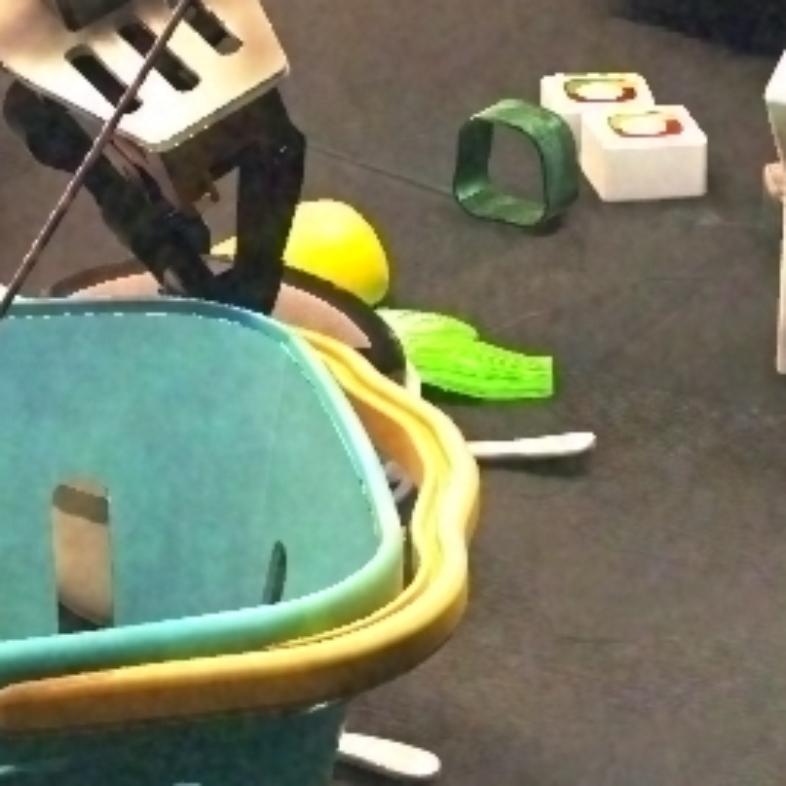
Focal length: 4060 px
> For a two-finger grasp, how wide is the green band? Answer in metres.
0.04 m
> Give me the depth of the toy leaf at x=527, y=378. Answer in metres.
1.26 m
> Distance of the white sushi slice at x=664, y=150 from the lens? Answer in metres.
1.40 m
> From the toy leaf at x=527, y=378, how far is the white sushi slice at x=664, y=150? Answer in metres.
0.17 m
